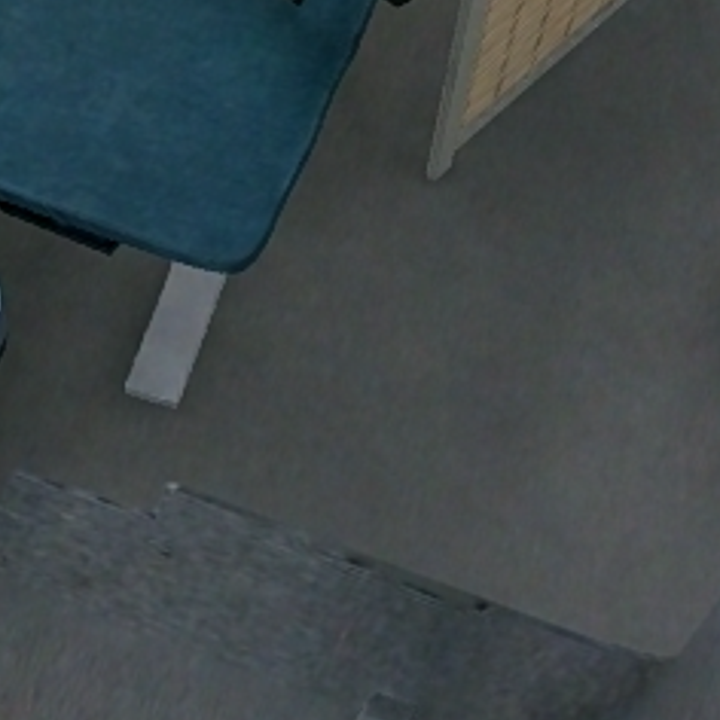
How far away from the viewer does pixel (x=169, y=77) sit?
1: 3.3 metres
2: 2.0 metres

2

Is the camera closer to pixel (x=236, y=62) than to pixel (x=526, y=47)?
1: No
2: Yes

2

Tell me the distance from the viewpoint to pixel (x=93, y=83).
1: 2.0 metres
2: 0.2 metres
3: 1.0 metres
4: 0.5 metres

1

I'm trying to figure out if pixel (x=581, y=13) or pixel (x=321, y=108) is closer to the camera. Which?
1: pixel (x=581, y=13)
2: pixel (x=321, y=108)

2

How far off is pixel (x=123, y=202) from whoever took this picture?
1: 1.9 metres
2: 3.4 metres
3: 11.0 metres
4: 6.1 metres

1

